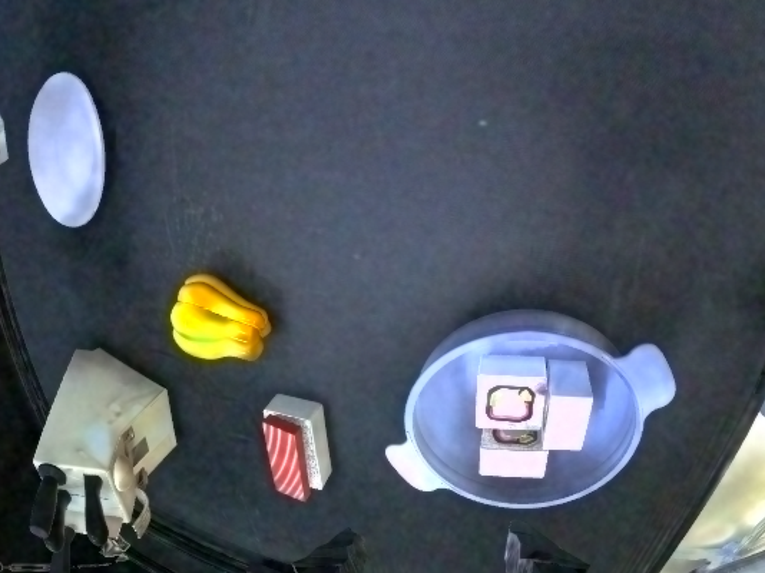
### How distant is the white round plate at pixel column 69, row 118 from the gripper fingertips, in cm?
Looks like 37.4 centimetres.

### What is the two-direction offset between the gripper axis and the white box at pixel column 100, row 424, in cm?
The gripper should go 25.3 centimetres left and 3.3 centimetres down.

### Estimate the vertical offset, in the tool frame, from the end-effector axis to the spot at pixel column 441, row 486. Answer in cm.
In the tool frame, the vertical correction needed to align with the spot at pixel column 441, row 486 is 2.9 centimetres down.

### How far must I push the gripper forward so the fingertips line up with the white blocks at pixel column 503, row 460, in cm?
Approx. 8.5 centimetres.

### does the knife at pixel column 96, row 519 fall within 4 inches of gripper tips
no

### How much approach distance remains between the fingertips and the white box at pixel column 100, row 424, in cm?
11.1 centimetres along the approach axis.

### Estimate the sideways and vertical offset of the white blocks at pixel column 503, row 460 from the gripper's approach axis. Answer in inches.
You'd move 1.4 inches right and 0.5 inches down.

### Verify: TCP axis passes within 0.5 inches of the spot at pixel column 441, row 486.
no

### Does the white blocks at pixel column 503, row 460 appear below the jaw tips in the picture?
No.

